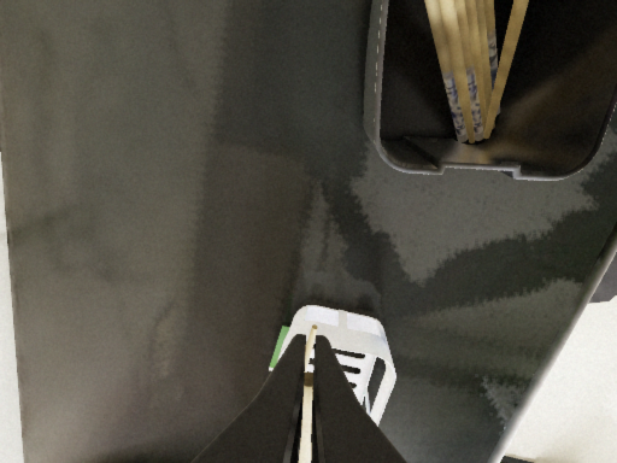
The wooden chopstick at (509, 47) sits 212 millimetres from the camera.
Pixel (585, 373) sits 1301 millimetres from the camera.
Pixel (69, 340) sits 389 millimetres from the camera.
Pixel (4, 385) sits 395 millimetres from the camera.
